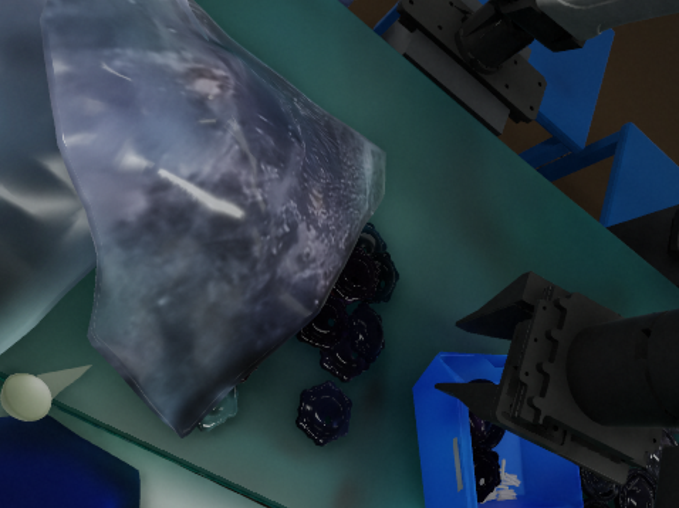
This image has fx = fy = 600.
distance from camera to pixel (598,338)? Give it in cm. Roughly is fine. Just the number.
31
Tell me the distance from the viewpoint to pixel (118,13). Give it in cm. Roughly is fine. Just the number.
40
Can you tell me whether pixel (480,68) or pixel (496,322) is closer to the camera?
pixel (496,322)
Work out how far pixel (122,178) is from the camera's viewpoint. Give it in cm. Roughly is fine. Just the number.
36
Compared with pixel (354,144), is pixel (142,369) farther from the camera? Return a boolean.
false
